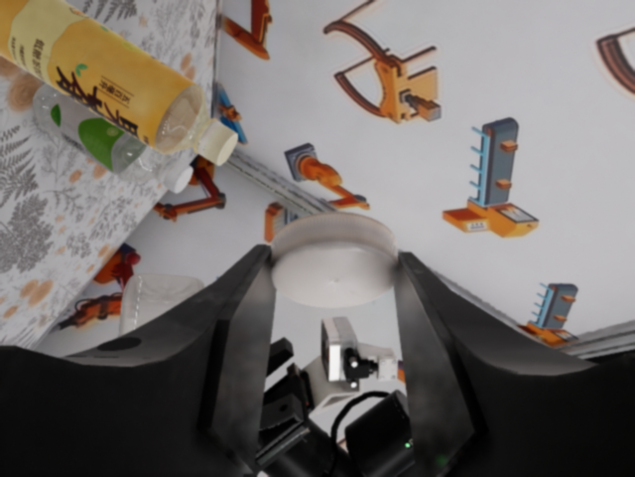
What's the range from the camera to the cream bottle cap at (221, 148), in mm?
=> 357 millimetres.
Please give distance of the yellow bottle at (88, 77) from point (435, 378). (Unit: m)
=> 0.35 metres.
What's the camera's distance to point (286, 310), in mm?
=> 988 millimetres.
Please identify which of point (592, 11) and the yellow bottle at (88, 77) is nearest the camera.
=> The yellow bottle at (88, 77).
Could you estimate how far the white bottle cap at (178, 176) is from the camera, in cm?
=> 47 centimetres.
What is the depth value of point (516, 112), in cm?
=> 65 centimetres.
